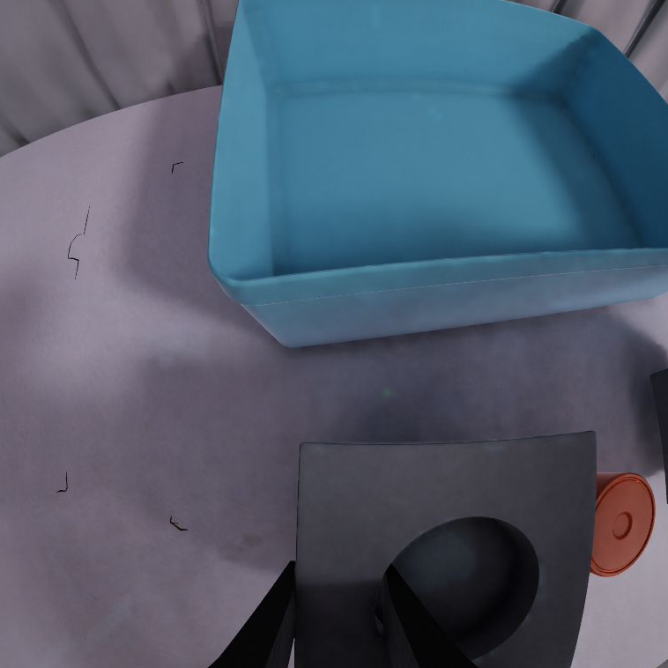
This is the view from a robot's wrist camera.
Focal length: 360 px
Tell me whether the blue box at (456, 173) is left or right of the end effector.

From what I can see, right.

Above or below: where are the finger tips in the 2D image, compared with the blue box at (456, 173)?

In the 2D image, the finger tips are below the blue box at (456, 173).

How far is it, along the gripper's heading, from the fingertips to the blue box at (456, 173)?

Approximately 20.3 cm.

